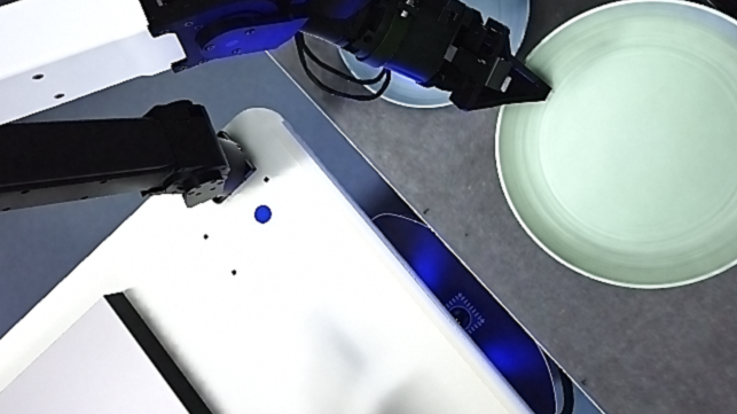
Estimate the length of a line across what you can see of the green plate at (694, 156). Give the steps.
Real size ≈ 19.8 cm
Edges: (587, 276), (717, 10)
Apparent size = sqrt((717 - 587)^2 + (276 - 10)^2) = 296 px
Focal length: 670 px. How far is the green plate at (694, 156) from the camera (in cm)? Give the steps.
Distance from the camera = focal length * real size / apparent size = 670 * 19.8 / 296 = 44.8 cm
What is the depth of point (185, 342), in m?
0.714
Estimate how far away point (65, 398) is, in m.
0.701
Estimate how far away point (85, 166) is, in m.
0.491
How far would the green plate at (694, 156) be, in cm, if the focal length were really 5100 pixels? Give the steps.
Distance from the camera = focal length * real size / apparent size = 5100 * 19.8 / 296 = 341.1 cm
